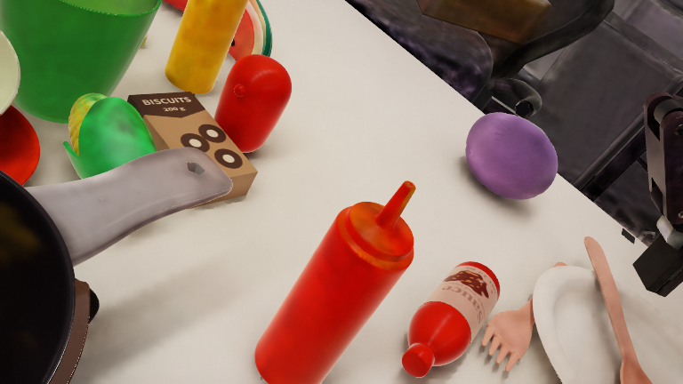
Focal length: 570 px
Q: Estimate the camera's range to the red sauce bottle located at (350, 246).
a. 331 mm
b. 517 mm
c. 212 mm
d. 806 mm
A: c.
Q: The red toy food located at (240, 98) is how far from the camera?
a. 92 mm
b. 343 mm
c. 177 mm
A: b.
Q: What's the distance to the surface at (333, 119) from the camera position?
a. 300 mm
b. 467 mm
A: b.
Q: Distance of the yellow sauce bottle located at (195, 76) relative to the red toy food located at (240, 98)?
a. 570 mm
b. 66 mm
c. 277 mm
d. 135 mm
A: b.
